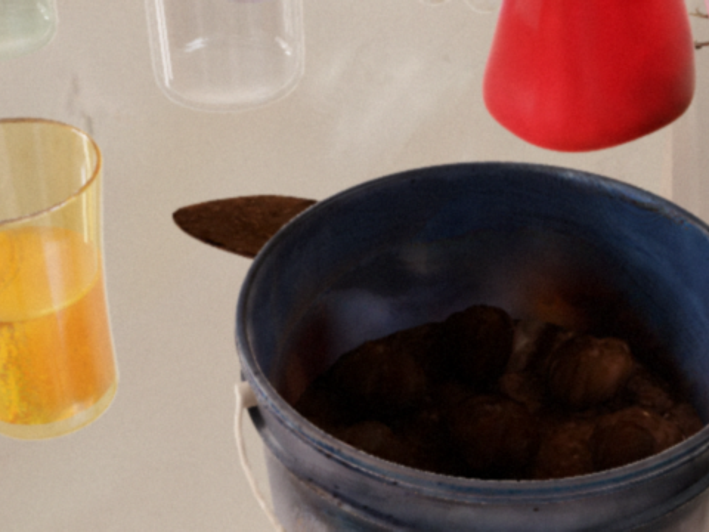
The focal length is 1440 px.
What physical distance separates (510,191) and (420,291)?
52 mm

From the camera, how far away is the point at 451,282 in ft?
1.764

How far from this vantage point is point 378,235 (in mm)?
516

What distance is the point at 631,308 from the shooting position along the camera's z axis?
0.519 meters

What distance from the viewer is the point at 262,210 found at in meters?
0.747

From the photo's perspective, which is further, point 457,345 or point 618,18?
point 618,18

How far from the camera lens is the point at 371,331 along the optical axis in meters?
0.536

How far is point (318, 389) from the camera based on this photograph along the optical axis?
517mm

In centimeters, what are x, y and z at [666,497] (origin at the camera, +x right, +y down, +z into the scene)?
(8.8, 6.5, 40.6)

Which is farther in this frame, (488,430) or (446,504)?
(488,430)

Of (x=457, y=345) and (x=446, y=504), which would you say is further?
(x=457, y=345)

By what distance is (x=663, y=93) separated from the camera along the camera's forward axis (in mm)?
787

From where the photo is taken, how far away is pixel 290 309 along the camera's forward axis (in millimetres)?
495

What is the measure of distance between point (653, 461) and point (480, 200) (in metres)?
0.154

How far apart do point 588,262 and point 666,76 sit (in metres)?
0.294

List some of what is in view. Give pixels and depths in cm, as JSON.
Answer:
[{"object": "soil clod", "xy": [594, 382], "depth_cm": 49.4}]

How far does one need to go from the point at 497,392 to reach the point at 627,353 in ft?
0.157

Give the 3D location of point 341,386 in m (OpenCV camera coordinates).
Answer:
(-0.004, 0.042, 0.499)
